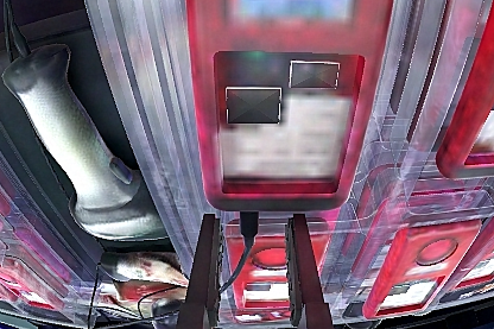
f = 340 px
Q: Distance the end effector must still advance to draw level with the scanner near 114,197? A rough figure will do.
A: Close to 6 cm.
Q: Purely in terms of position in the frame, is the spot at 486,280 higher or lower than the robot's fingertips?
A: In the frame, the spot at 486,280 appears lower than the robot's fingertips.
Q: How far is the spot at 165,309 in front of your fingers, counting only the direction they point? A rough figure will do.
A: 9 cm.
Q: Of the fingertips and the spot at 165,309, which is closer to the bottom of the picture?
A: The spot at 165,309 is closer to the bottom edge than the fingertips.
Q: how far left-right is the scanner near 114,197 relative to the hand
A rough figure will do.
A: Estimate: 9 cm to the left.
